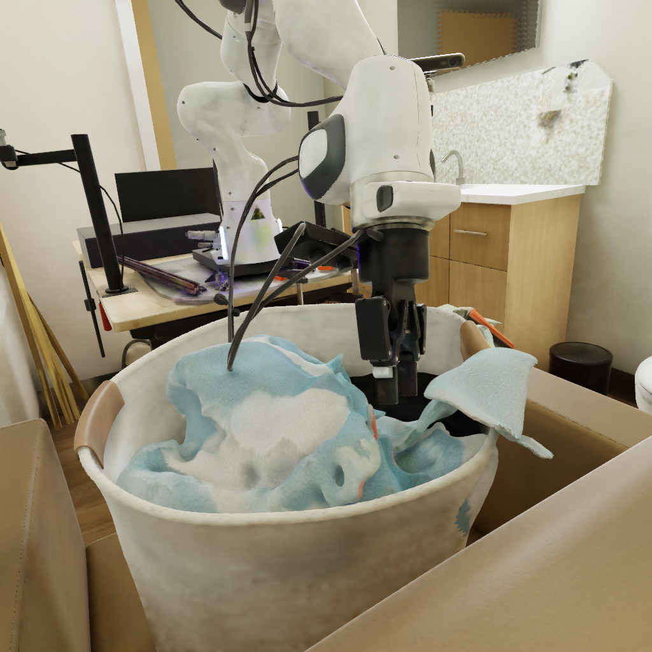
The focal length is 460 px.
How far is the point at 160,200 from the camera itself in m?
1.660

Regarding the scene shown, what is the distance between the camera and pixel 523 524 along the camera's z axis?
0.212 meters

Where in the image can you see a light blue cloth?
(496,386)

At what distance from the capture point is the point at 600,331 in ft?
6.299

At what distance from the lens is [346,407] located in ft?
1.381

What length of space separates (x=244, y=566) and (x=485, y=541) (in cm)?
20.5

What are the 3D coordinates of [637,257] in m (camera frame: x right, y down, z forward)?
(1.173, -0.258, 1.722)

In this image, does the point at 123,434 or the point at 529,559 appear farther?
the point at 123,434

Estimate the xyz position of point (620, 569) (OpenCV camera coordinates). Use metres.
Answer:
(0.113, 0.093, 0.176)

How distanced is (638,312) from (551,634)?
197.4 cm

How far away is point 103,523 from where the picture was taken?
141.1 cm

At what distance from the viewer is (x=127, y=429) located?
19.84 inches

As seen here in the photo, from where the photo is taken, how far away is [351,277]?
3.695 feet

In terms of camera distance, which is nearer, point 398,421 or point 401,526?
point 401,526

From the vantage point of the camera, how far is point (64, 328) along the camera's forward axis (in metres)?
2.004

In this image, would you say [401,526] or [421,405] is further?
[421,405]

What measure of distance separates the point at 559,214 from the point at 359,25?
152.3 cm

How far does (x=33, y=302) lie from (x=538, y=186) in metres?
2.177
